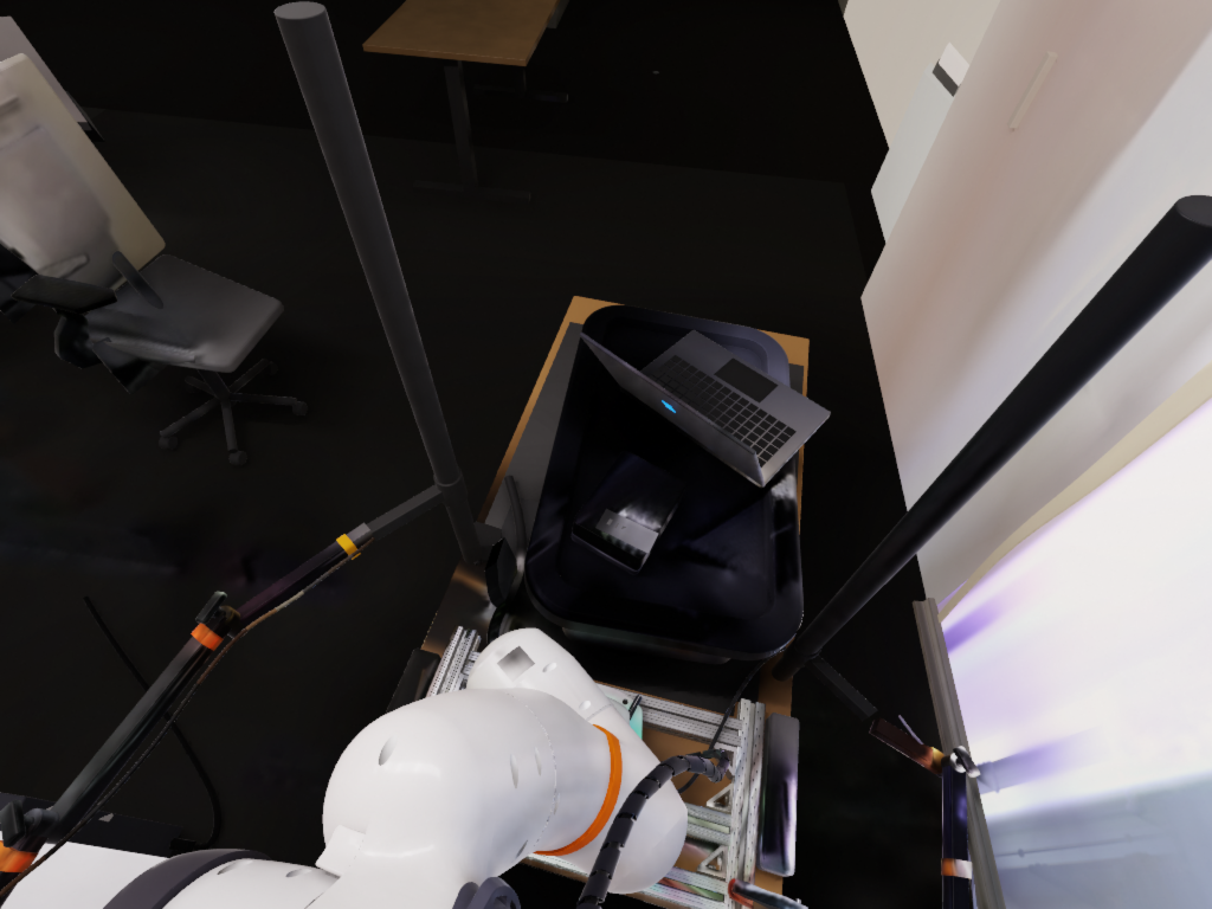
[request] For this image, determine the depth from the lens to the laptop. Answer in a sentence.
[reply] It's 41.4in away.
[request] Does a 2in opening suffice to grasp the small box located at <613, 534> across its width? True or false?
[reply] False.
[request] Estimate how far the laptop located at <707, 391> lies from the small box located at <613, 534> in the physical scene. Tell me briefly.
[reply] Around 14.0in, point to point.
